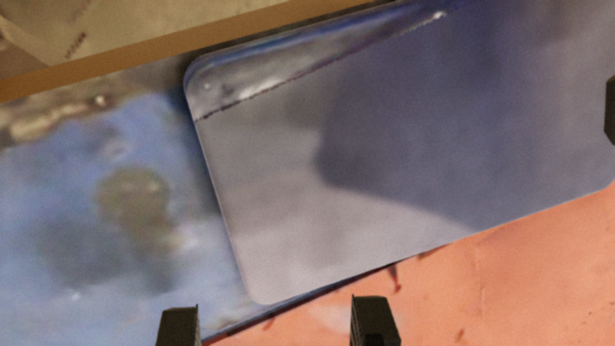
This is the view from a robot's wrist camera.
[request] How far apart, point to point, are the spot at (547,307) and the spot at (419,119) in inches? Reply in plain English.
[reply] Best guess: 4.3 inches.
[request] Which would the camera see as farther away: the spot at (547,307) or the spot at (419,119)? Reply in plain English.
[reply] The spot at (547,307) is further.
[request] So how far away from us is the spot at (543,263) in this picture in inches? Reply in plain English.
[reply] About 9.2 inches from the camera.
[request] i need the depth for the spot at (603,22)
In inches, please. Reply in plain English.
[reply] That's 7.3 inches.
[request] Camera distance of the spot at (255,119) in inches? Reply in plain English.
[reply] Approximately 6.4 inches.
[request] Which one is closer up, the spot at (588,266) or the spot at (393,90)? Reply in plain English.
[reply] It looks like the spot at (393,90) is nearer.
